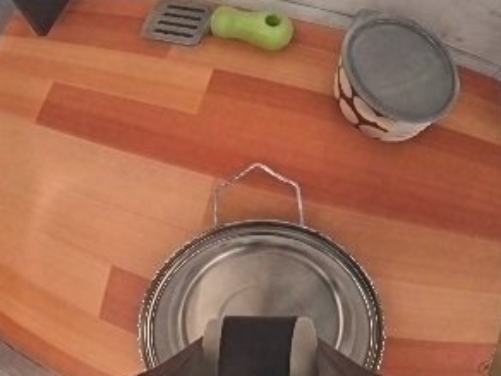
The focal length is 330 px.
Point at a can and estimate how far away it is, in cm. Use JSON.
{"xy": [354, 112], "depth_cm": 15.8}
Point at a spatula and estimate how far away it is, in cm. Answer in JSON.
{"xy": [199, 21], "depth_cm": 18.7}
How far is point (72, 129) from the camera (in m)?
0.17
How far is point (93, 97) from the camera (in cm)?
17.6
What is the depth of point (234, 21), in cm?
17.1
